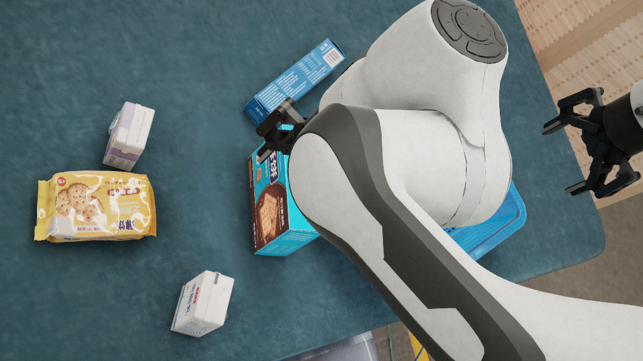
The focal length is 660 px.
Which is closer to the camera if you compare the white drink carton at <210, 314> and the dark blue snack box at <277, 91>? the white drink carton
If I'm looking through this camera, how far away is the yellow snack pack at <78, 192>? ~86.9 centimeters
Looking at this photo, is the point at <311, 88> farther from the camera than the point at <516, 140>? nope
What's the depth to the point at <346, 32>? ~126.8 centimeters
